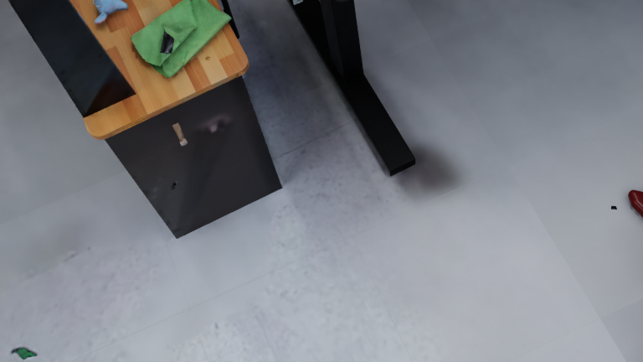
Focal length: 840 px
Which is the more distant of the green cloth near (180,35) and the spot at pixel (385,323)?
The spot at pixel (385,323).
Could you estimate how far the spot at pixel (511,10) is from the camera?
2.12 m.
Distance of the spot at pixel (244,300) from the lens?
1.87 m.
Check if the spot at pixel (148,45) is closer to camera than the spot at pixel (290,161). Write 1 for yes and 0 for no.
1
how far away is the spot at pixel (257,247) from the camera in this shot
1.92 m.
How far does the spot at pixel (372,327) lie from the point of view of this shot?
1.81 m.
